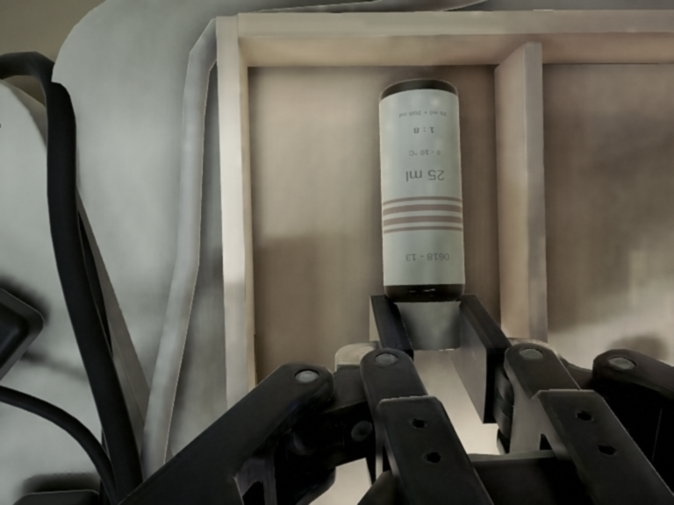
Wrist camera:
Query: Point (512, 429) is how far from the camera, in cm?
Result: 12.3
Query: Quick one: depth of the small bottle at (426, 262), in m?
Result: 0.156
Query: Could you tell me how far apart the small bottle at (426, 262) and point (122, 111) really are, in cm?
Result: 10.8
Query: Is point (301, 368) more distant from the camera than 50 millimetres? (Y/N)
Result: Y
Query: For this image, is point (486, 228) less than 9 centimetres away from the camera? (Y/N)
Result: N
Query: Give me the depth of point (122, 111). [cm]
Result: 18.0
